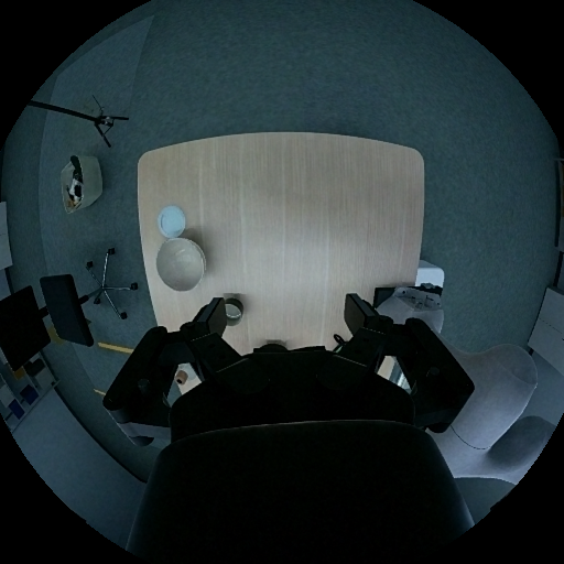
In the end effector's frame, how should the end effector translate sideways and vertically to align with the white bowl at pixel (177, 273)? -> Left by 9.4 in / down by 2.5 in.
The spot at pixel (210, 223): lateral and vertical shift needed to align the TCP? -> Left by 6.0 in / up by 1.8 in.
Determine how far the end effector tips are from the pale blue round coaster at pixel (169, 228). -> 16.2 in.
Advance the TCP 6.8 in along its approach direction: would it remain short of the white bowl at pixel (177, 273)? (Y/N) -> Y.
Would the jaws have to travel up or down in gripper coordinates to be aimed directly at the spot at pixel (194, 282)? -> Down.
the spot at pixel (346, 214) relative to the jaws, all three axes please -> Right by 5.5 in / up by 2.5 in / forward by 12.2 in.
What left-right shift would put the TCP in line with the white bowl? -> Left by 9.4 in.
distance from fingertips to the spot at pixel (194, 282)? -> 13.9 in.
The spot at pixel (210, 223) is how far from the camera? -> 17.2 in.
